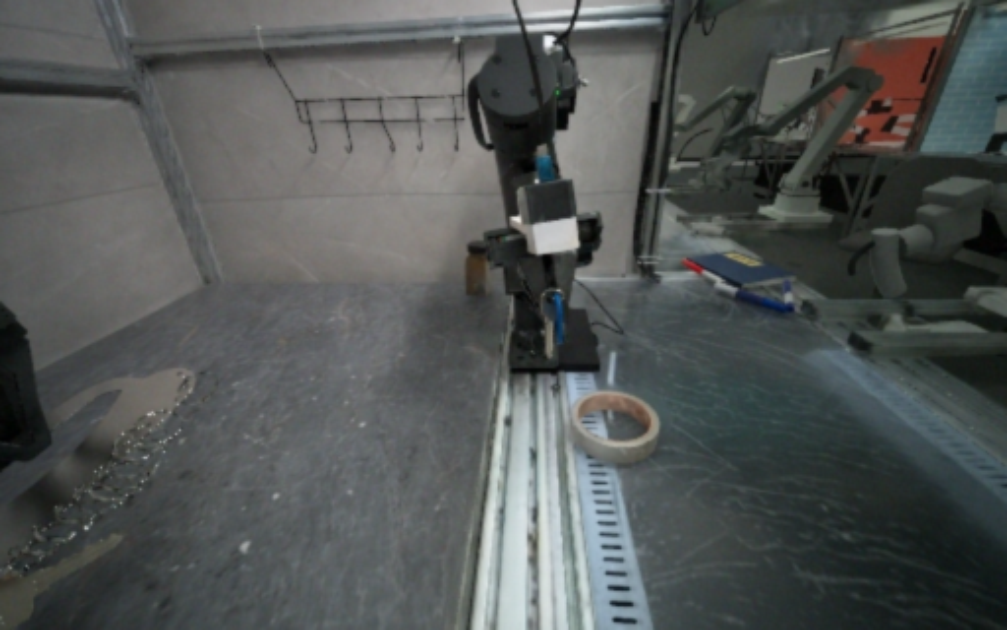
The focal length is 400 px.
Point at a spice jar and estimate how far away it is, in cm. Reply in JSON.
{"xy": [480, 270], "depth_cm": 78.6}
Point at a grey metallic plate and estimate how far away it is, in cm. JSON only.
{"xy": [138, 412], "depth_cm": 24.7}
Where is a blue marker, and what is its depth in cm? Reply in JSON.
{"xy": [770, 304], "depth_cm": 70.7}
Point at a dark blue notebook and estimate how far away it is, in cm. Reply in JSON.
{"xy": [718, 264], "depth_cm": 90.0}
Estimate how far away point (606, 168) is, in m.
0.828
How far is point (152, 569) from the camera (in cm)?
32.8
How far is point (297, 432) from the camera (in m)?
0.471
